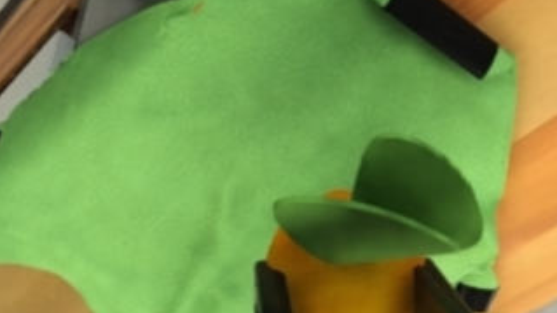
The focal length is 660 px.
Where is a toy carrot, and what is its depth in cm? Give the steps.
Location: (358, 305)
Endpoints: (335, 190), (413, 311)
Size in the image = √((413 - 335)² + (311 - 190)²) = 144 px
Real size ≈ 3.5 cm
Depth = focal length × real size / size in the image = 660 × 3.5 / 144 = 16.0 cm
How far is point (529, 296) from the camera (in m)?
0.344
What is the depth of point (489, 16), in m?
0.236
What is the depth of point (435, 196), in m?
0.129
